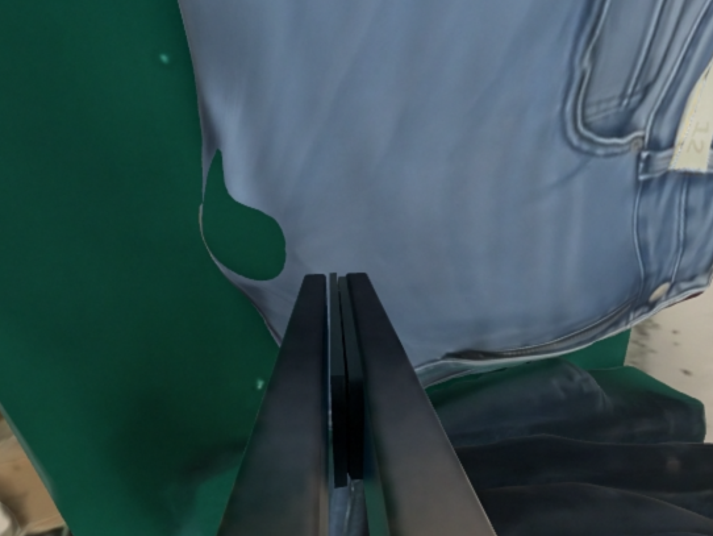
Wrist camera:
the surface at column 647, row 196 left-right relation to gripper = right
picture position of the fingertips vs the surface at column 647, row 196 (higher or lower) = lower
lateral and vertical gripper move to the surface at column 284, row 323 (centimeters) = left by 2.4, down by 3.2
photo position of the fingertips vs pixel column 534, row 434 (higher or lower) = higher
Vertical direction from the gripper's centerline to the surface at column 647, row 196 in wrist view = up
